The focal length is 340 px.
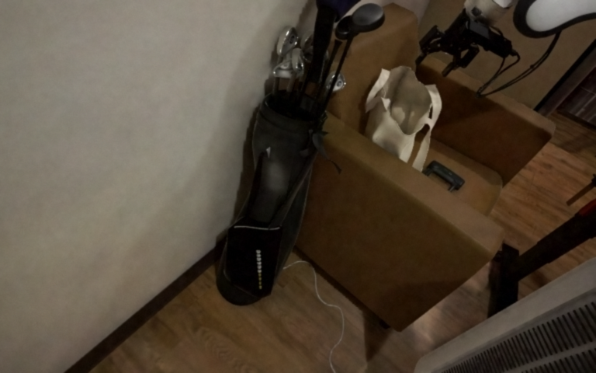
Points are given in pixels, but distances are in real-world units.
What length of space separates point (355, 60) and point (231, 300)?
0.967 m

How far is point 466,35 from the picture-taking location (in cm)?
75.4

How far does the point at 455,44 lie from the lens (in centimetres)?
86.1

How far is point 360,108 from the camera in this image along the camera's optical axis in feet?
3.660

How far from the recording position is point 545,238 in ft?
4.441

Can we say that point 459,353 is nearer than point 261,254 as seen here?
Yes

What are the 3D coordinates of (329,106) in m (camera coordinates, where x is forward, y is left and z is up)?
(1.036, -0.096, 0.242)

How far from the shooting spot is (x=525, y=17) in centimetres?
66.5

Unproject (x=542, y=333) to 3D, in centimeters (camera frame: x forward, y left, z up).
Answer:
(56.8, -40.9, -24.6)

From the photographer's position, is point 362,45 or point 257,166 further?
point 362,45

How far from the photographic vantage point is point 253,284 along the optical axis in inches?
46.88

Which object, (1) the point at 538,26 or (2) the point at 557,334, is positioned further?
(1) the point at 538,26

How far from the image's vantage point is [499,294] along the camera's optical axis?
57.27 inches

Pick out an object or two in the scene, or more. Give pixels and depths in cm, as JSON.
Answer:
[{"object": "golf bag", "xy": [251, 263], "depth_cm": 114.4}, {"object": "wood club", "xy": [368, 20], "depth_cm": 78.3}, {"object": "white bag", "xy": [401, 99], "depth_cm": 121.8}, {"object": "iron club", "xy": [285, 35], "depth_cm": 85.1}]

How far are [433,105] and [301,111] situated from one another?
40.6 centimetres

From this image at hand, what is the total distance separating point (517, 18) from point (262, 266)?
0.951 metres

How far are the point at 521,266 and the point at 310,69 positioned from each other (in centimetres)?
125.0

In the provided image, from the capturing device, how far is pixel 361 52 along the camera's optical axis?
1.040 meters
